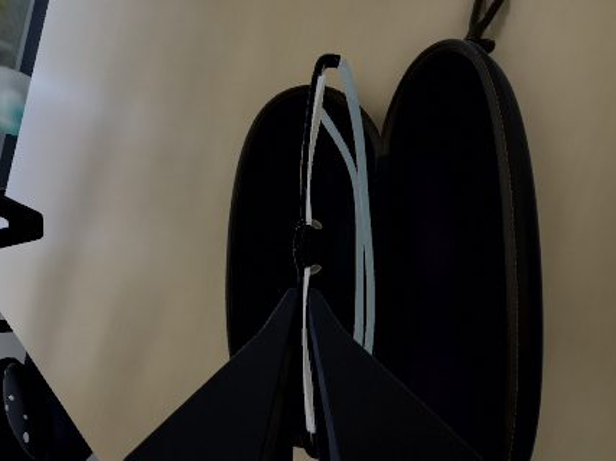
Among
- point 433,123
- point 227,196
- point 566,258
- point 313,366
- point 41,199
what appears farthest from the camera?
point 41,199

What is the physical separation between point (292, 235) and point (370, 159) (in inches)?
2.27

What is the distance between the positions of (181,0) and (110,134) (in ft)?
0.489

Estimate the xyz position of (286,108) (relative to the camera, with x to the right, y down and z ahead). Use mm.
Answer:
(-11, -60, 148)

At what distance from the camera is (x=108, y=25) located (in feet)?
1.103

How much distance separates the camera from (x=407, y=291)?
0.143 m

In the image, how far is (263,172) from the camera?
0.154 metres

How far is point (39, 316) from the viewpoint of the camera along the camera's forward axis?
1.171ft

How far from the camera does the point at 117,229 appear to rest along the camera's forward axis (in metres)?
0.286

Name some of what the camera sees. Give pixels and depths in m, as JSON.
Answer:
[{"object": "folded glasses", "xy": [312, 108], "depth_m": 0.103}]

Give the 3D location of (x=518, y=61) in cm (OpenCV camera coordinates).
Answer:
(9.3, -7.5, 13.4)

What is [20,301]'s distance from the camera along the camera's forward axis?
0.391m

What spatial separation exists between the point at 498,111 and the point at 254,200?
0.106m

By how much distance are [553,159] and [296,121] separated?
11.5cm

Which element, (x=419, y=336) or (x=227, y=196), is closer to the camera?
(x=419, y=336)

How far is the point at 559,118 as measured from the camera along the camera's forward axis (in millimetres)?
125

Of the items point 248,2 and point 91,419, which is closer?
point 248,2

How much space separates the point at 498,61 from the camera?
13.8cm
